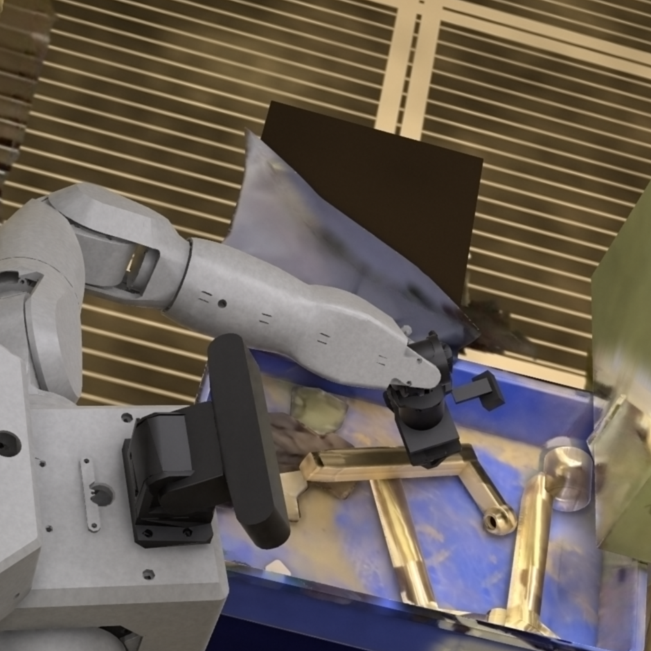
Looking at point (152,582) and the l-shaped bar located at (497,514), what sits nearer the lens is point (152,582).
From the look of it, point (368,278) is 2.4 m from the camera.
Point (9,384) appears at a camera distance of 1.4 m.
The z-distance from the camera to point (316,310) is 2.1 m.
From where the picture was taken, point (330,469) is about 2.3 m away.
